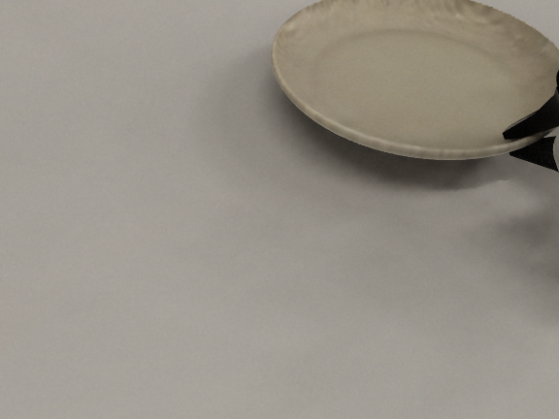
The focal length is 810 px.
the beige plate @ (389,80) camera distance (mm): 543
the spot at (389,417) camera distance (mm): 405
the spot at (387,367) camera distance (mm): 426
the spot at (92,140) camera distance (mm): 544
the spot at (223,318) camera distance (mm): 444
